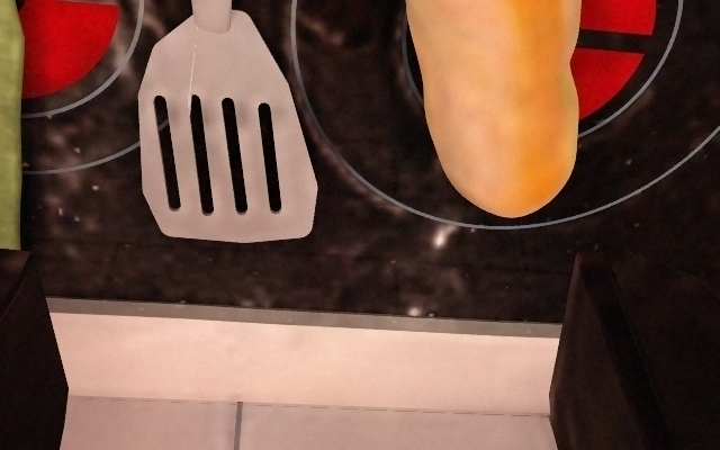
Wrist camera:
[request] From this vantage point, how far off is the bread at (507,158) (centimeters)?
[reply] Roughly 15.9 centimeters.
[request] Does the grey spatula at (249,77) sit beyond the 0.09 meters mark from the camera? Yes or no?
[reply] Yes
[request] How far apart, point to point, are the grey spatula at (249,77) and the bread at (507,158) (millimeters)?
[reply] Looks like 57 millimeters.
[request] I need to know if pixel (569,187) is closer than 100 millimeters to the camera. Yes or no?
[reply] No
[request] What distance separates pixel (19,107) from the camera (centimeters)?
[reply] 17.0 centimeters from the camera.
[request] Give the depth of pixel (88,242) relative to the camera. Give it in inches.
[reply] Somewhere near 7.8 inches.
